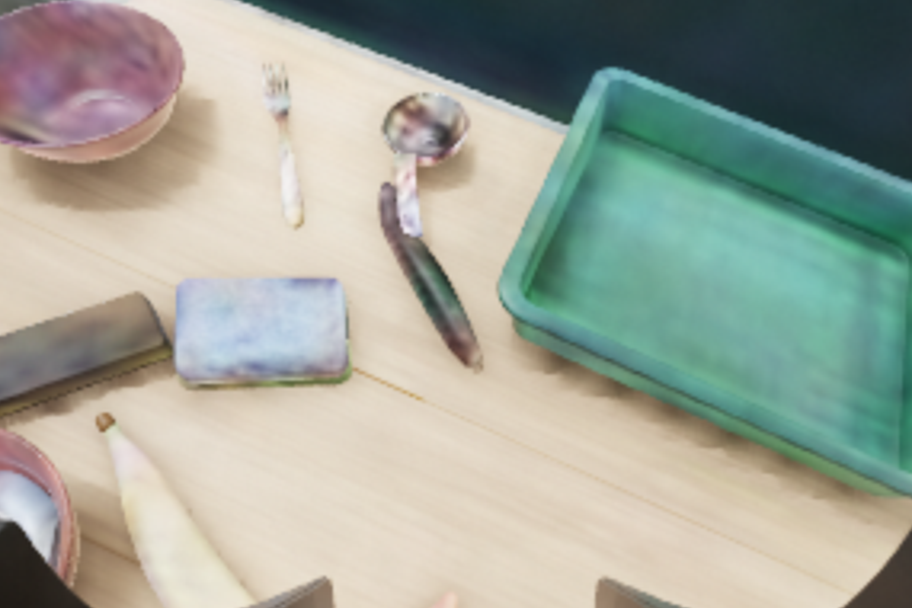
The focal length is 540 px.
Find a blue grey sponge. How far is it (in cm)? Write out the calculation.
Pixel: (241, 312)
Edges: (176, 334), (348, 334)
Span in the image = 348 - 176 = 172 px
Actual span ≈ 11.3 cm
Distance from the camera = focal length × actual span / span in the image = 540 × 11.3 / 172 = 35.5 cm
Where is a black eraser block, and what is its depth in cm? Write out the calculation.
Pixel: (4, 369)
Edges: (32, 325), (55, 396)
Span in the image = √((55 - 32)² + (396 - 325)²) = 75 px
Actual span ≈ 4.8 cm
Distance from the camera = focal length × actual span / span in the image = 540 × 4.8 / 75 = 34.6 cm
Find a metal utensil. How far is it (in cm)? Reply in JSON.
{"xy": [289, 180], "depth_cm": 44.7}
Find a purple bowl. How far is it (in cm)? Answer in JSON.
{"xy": [84, 110], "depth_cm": 45.9}
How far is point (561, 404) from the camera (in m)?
0.394
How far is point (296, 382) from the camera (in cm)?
37.0
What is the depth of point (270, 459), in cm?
34.9
